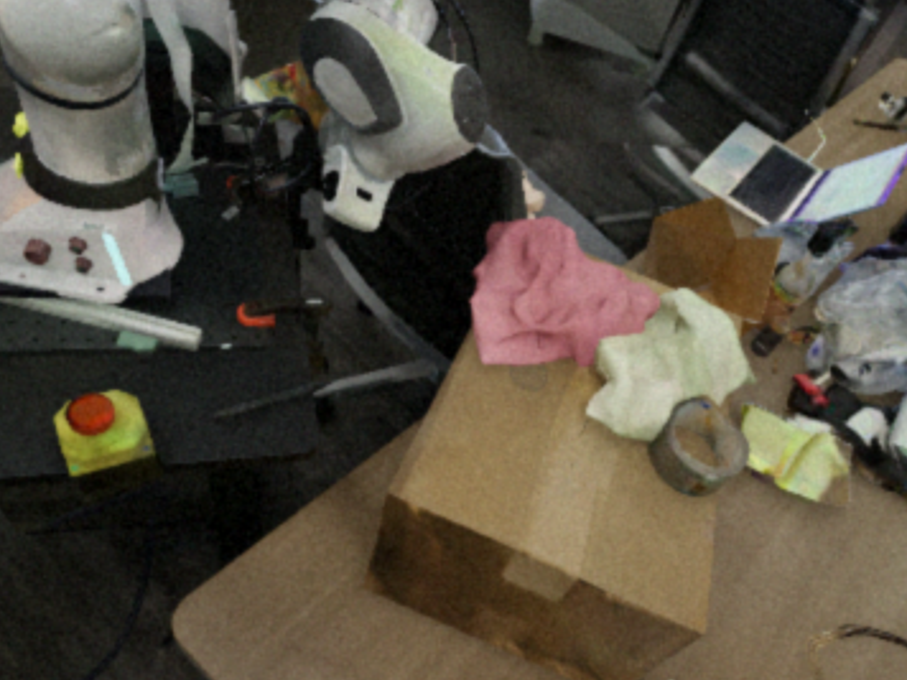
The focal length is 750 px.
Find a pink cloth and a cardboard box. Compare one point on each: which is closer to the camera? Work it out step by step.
Pink cloth: at (541, 309), depth ≈ 90.1 cm
Cardboard box: at (589, 587), depth ≈ 75.5 cm
Depths: 75.5 < 90.1
Closer: cardboard box
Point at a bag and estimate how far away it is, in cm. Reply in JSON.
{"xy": [895, 342], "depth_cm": 134.0}
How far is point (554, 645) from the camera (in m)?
0.894
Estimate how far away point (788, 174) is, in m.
1.682
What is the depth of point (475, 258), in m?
1.294
